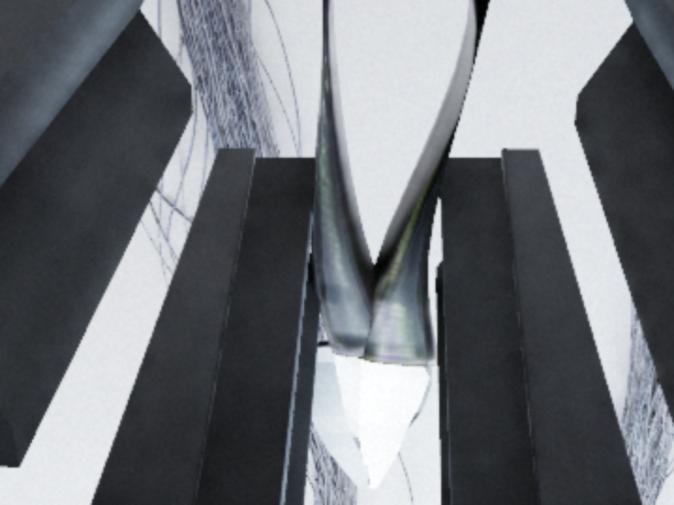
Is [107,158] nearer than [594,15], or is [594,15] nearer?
[107,158]

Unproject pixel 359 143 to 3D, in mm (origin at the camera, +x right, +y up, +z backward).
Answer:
(5, 26, -264)

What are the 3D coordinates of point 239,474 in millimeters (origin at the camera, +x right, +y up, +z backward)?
(-9, -20, -102)

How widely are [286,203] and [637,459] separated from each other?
9.14 inches

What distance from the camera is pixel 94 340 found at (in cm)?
31.3

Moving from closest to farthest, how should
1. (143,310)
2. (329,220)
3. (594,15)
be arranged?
(329,220) → (594,15) → (143,310)

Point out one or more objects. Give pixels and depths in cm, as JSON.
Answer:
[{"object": "dark thread snips", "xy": [370, 316], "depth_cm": 14.8}]

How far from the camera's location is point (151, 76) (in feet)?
0.337

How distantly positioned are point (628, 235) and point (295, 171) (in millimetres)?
60

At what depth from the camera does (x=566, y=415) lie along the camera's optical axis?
0.343 ft

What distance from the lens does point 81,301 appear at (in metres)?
0.075

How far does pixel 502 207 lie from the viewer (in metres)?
0.130

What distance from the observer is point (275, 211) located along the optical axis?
130 mm

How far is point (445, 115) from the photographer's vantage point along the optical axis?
0.129 metres

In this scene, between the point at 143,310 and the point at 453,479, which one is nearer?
the point at 453,479

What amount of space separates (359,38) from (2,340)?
0.619 feet

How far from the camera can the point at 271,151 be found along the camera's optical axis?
0.863 ft
